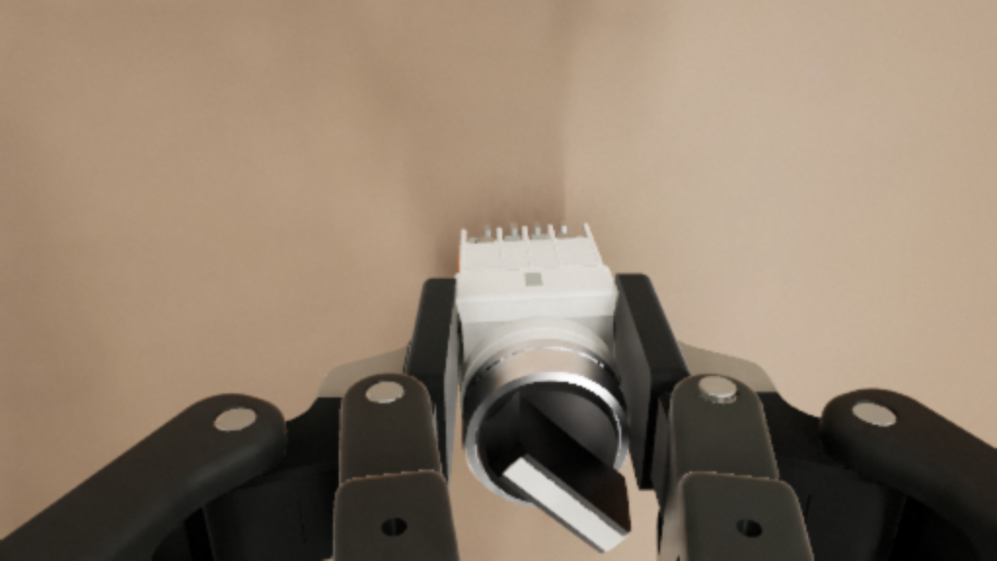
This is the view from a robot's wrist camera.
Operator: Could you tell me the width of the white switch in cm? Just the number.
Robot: 2.9
